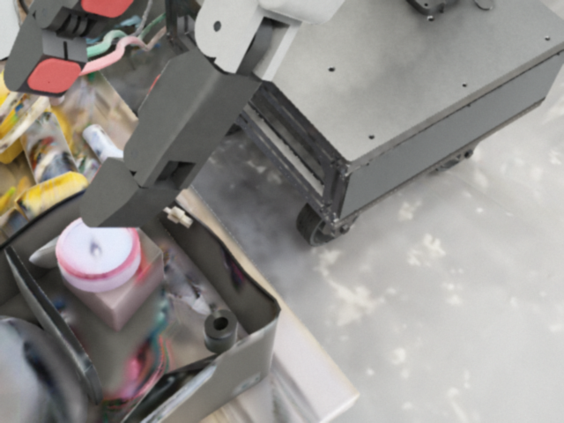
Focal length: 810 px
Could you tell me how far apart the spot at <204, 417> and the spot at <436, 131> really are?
I get 0.73 meters.
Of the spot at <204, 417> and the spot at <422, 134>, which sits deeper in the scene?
The spot at <422, 134>.
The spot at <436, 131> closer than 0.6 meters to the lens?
No.
